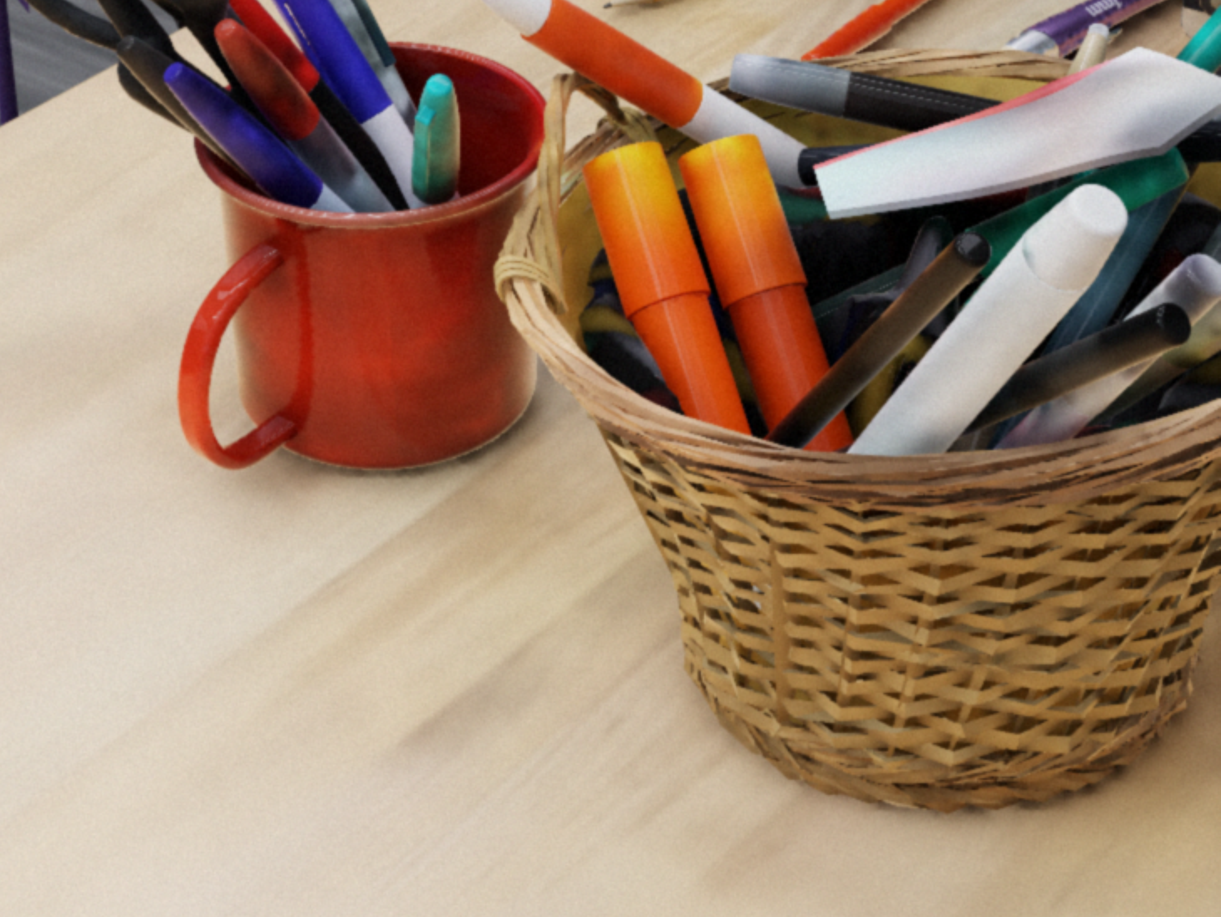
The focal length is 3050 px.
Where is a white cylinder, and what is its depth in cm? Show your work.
Position in the image: (949, 399)
Opposite edges: (963, 308), (1025, 360)
Size in the image = sqrt((1025 - 963)^2 + (360 - 308)^2) = 81 px
Actual size ≈ 1.5 cm
Distance from the camera = focal length * actual size / size in the image = 3050 * 1.5 / 81 = 56.5 cm
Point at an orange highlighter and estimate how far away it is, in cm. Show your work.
Position in the image: (740, 169)
Opposite edges: (717, 294), (801, 266)
Size in the image = sqrt((801 - 717)^2 + (294 - 266)^2) = 89 px
Actual size ≈ 1.9 cm
Distance from the camera = focal length * actual size / size in the image = 3050 * 1.9 / 89 = 65.1 cm
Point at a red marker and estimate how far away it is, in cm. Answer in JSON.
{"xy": [288, 99], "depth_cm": 74.2}
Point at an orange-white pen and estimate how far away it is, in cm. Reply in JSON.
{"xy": [644, 76], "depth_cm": 68.1}
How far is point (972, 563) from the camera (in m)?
0.614
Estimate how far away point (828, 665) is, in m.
0.655
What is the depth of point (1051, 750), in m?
0.664
